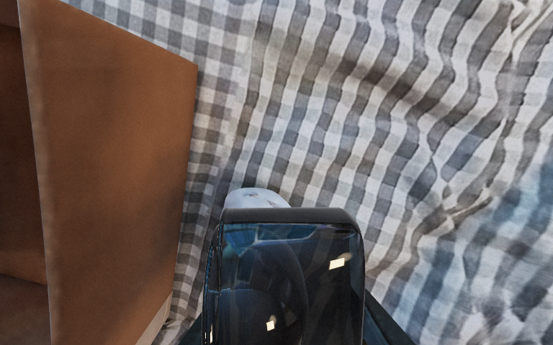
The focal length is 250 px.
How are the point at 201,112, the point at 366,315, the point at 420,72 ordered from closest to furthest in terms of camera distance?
the point at 366,315 < the point at 420,72 < the point at 201,112

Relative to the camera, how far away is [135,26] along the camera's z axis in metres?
0.165

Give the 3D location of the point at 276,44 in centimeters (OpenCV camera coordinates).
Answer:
(0.0, -8.3, 16.2)

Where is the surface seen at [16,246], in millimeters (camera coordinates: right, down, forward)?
(-229, 65, 220)

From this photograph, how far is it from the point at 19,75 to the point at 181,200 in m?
0.144

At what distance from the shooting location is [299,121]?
0.176m

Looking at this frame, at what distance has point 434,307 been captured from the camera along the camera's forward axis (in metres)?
0.172

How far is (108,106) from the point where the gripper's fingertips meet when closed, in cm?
10.3

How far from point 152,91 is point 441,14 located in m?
0.169

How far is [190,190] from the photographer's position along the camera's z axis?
195mm

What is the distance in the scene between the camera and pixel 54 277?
0.089 meters

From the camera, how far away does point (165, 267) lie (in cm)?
18.9

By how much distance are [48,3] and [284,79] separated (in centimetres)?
12.5

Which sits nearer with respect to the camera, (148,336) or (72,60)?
(72,60)

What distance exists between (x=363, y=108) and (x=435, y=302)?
0.142m

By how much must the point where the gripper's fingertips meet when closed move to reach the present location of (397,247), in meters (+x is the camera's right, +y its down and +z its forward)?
(0.081, 0.005, 0.084)

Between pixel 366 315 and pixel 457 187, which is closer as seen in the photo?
pixel 366 315

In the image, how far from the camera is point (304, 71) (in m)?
0.168

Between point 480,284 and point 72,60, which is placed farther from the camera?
point 480,284

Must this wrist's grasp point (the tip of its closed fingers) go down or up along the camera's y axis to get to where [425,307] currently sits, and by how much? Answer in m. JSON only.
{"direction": "down", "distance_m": 0.045}

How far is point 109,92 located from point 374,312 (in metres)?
0.122

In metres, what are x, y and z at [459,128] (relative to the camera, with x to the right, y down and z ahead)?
(0.119, -0.029, 0.163)

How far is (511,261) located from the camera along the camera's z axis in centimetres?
16.8

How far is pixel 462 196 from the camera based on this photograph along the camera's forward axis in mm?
169

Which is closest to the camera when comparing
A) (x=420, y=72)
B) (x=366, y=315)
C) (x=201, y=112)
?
(x=366, y=315)

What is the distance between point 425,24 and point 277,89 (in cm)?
9.7

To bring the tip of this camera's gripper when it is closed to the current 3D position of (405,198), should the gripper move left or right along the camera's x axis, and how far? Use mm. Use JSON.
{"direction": "right", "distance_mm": 83}
